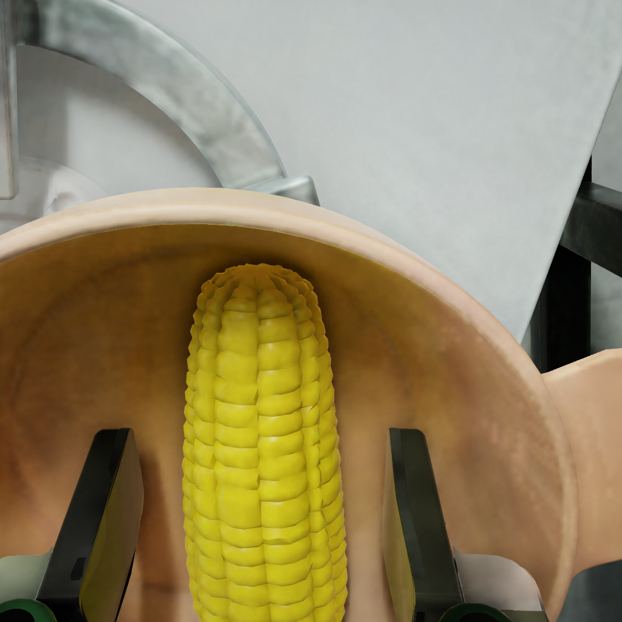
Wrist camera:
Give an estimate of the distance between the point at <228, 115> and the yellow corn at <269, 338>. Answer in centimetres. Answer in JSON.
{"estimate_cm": 5.7}
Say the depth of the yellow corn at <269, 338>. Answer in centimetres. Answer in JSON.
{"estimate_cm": 12.2}
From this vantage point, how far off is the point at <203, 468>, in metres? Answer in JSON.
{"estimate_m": 0.130}
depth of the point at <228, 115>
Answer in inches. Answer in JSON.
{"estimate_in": 6.1}
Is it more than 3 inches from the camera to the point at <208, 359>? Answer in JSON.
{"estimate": true}
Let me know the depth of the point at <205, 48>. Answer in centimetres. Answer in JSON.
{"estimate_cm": 16.0}
